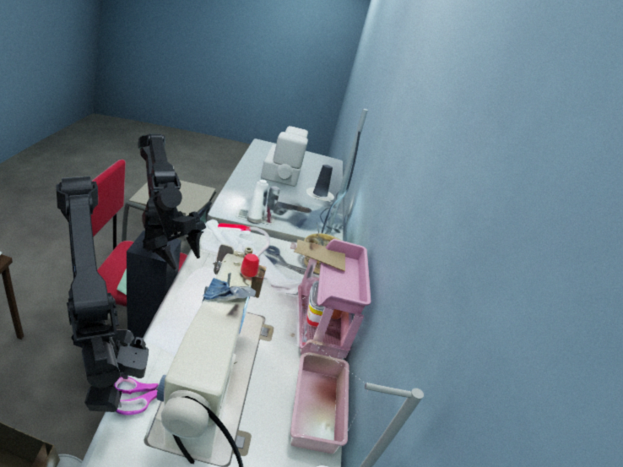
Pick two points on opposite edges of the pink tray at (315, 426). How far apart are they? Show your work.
Physical size ≈ 12.1 cm
Edges: (294, 399), (348, 406)
Size in the image = √((348 - 294)² + (406 - 399)²) = 54 px
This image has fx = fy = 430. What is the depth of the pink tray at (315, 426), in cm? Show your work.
Distance from the camera = focal length × physical size / size in the image = 430 × 12.1 / 54 = 96.4 cm
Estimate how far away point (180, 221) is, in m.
1.104
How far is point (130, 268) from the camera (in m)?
1.312
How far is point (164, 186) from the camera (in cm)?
111.3
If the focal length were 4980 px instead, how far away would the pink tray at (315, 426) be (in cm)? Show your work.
Distance from the camera = focal length × physical size / size in the image = 4980 × 12.1 / 54 = 1115.9 cm
